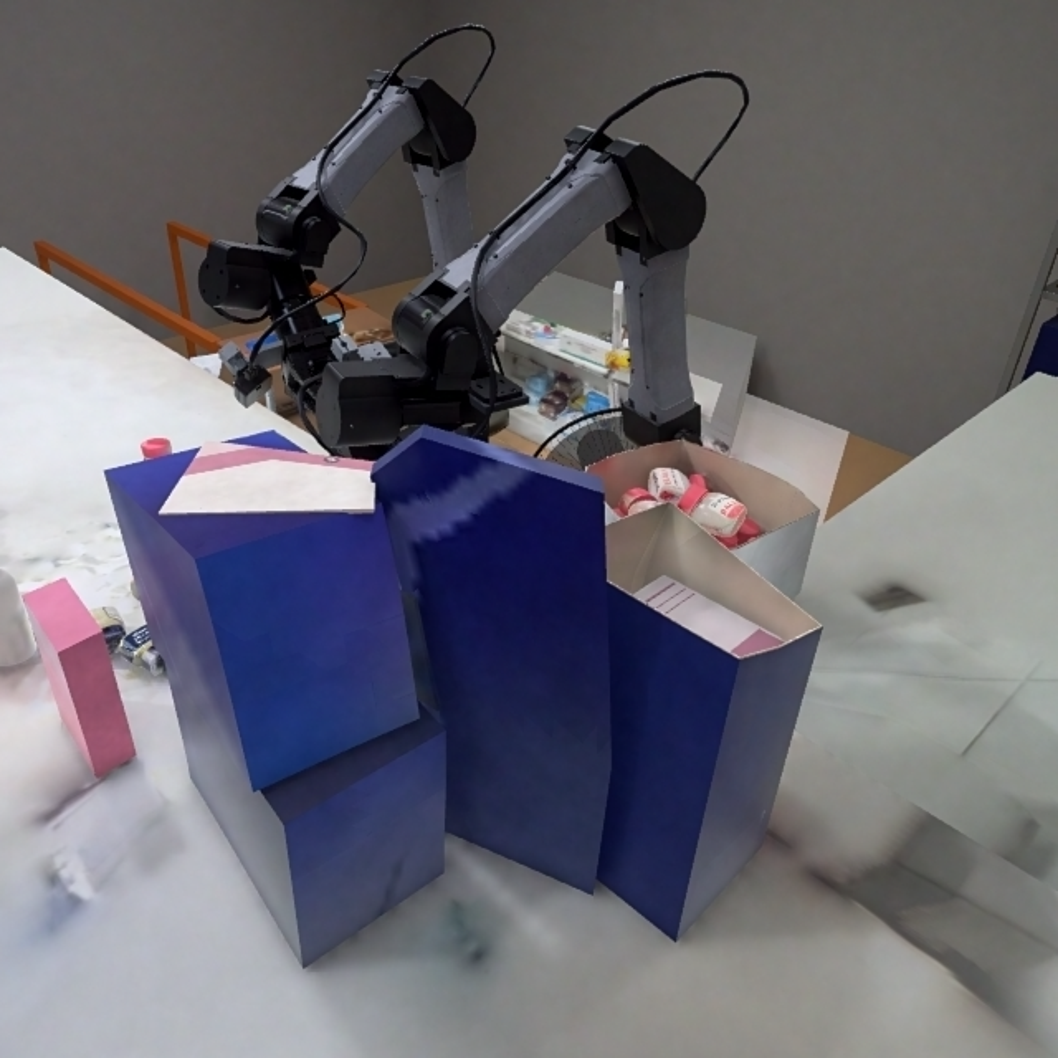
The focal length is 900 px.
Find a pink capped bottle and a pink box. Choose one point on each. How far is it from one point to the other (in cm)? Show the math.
Pink capped bottle: pixel (729, 519), depth ≈ 75.1 cm
Pink box: pixel (88, 673), depth ≈ 69.5 cm
Difference in the image plane ≈ 51.9 cm
Depth difference = 75.1 − 69.5 = 5.6 cm
Distance = √(difference in the image plane² + depth difference²) = √(51.9² + 5.6²) = 52.2 cm
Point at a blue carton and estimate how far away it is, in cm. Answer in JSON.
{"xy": [361, 802], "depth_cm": 57.6}
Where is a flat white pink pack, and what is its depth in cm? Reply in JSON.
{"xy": [270, 490], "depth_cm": 56.8}
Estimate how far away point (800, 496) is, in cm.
76.8
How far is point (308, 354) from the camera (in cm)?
102.9
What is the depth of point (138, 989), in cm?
59.5
